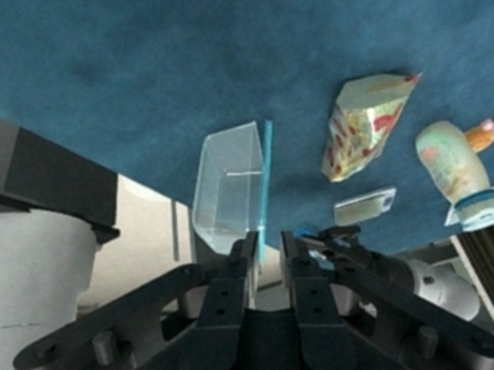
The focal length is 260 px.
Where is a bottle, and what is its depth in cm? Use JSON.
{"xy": [467, 170], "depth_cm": 32.6}
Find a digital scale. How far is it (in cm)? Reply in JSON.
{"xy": [358, 212], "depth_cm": 55.1}
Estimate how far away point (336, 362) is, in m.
0.056
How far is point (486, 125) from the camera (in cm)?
38.1
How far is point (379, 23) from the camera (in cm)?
22.7
